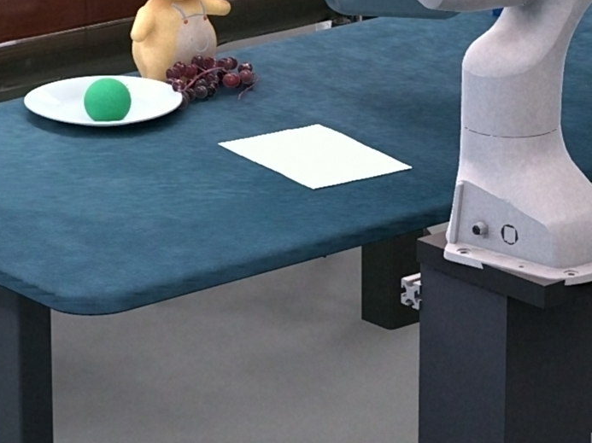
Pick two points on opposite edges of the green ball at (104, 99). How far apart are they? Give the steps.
Actual span ~ 6.0 cm
Opposite edges: (83, 99), (131, 99)
Span in the image = 131 - 83 = 48 px
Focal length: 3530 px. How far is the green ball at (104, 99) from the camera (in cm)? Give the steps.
Depth = focal length * actual span / span in the image = 3530 * 6.0 / 48 = 441.2 cm
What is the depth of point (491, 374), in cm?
394.9
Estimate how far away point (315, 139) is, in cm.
441.2
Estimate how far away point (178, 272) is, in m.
3.960
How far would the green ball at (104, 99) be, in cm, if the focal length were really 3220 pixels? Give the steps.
Depth = focal length * actual span / span in the image = 3220 * 6.0 / 48 = 402.5 cm
